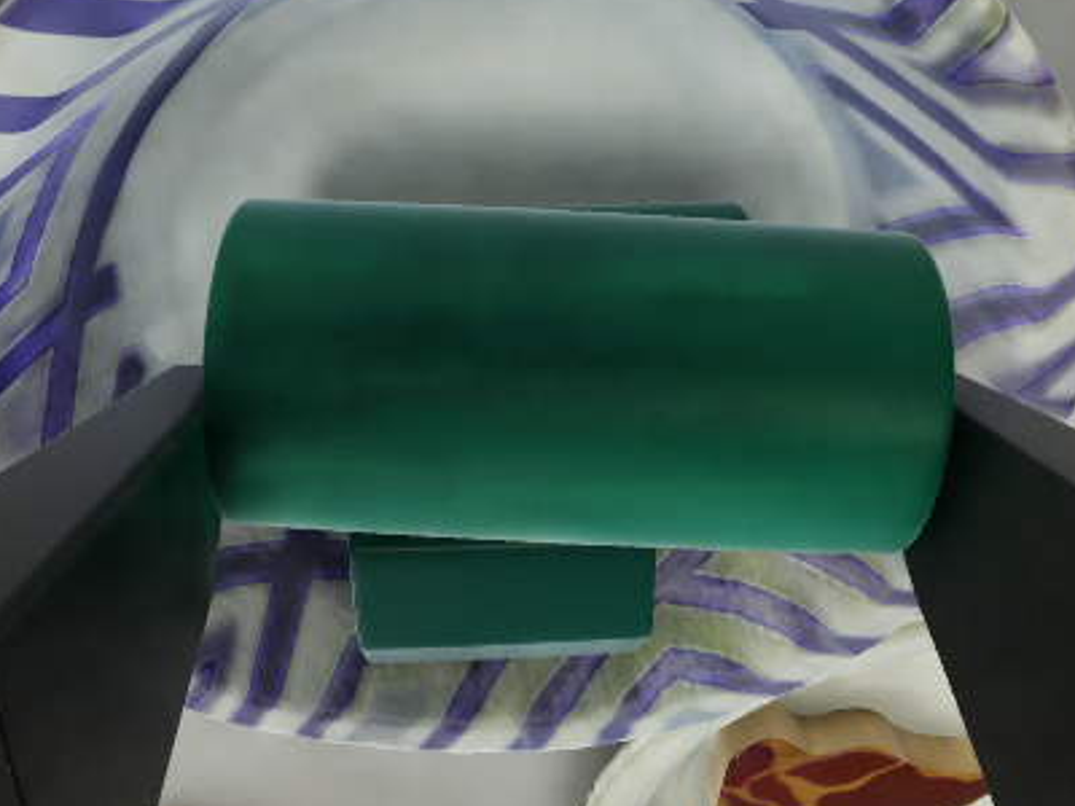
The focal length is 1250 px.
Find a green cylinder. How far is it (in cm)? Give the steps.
Location: (651, 415)
Edges: (201, 358), (954, 396)
Span in the image = sqrt((954 - 201)^2 + (396 - 358)^2) = 754 px
Physical span ≈ 6.0 cm
Depth = focal length * physical span / span in the image = 1250 * 6.0 / 754 = 9.9 cm
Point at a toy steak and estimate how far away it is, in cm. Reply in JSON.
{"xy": [858, 796], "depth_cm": 25.9}
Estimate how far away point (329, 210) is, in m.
0.104
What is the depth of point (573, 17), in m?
0.149
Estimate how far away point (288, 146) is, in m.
0.161
